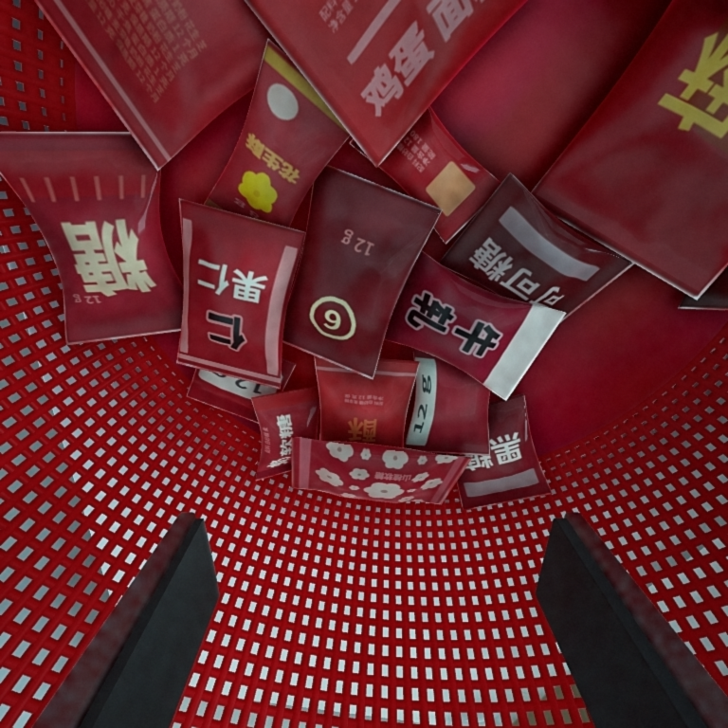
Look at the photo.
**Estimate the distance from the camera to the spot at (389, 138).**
I'd say 9.8 centimetres.

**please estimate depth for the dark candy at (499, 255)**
It's 11.7 centimetres away.

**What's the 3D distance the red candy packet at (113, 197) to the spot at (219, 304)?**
I'd say 4.2 centimetres.

